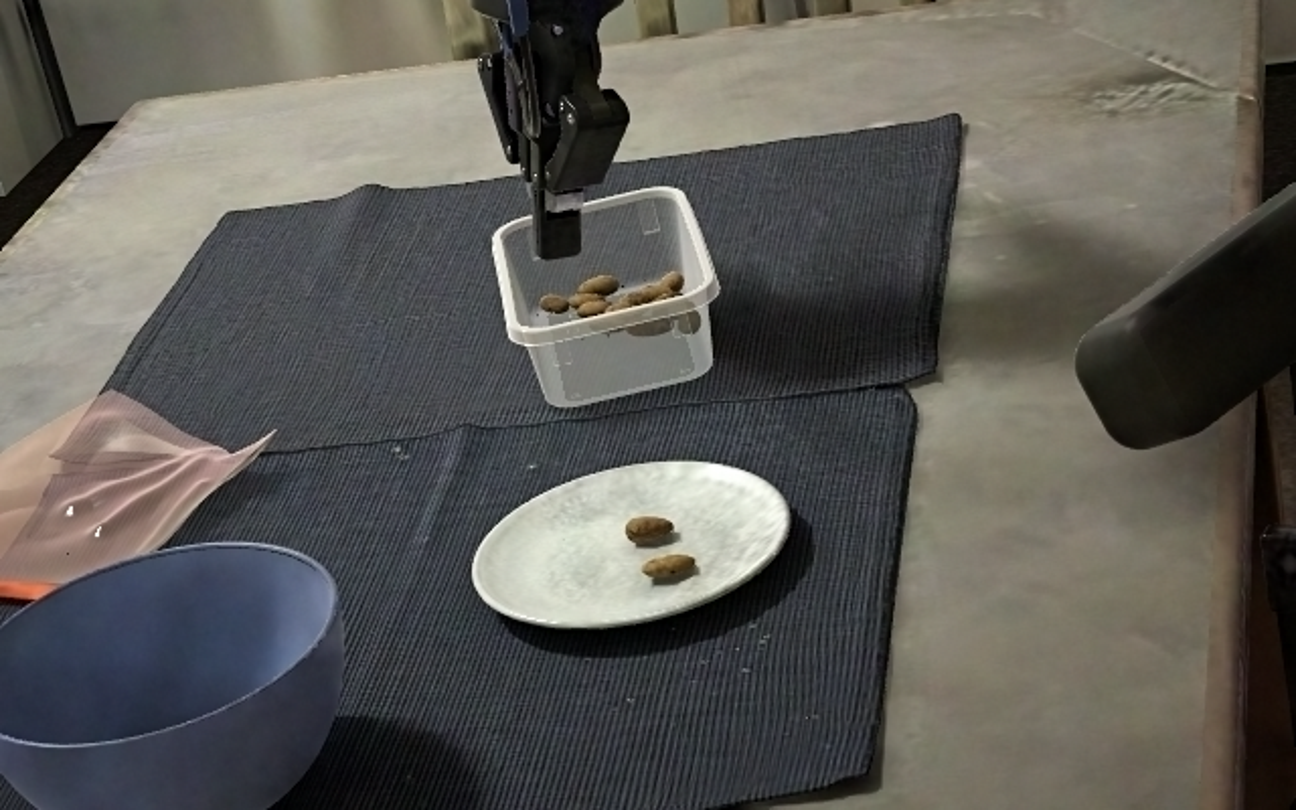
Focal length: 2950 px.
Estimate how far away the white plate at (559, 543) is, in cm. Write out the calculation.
Real size ≈ 14.0 cm
Opposite edges: (471, 580), (789, 509)
Apparent size = sqrt((789 - 471)^2 + (580 - 509)^2) = 326 px
Distance = focal length * real size / apparent size = 2950 * 14.0 / 326 = 126.7 cm
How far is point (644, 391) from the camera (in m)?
1.432
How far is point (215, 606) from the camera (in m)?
1.217
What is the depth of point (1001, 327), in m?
1.424
